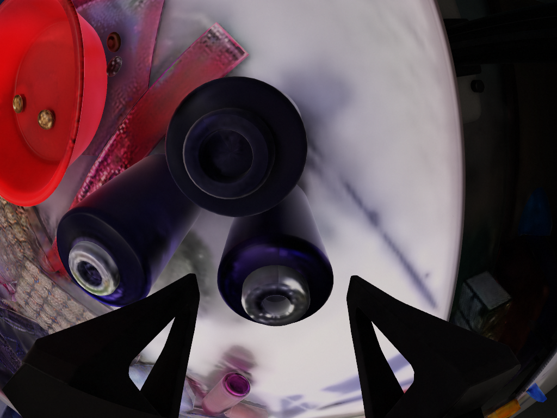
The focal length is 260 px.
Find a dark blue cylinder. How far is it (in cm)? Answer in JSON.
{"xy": [259, 250], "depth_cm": 9.3}
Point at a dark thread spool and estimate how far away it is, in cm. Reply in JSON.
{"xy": [225, 171], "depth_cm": 7.7}
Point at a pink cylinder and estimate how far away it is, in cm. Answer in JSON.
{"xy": [222, 402], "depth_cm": 24.1}
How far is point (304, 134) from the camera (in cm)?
7.6
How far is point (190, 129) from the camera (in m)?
0.066
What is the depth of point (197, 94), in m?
0.069
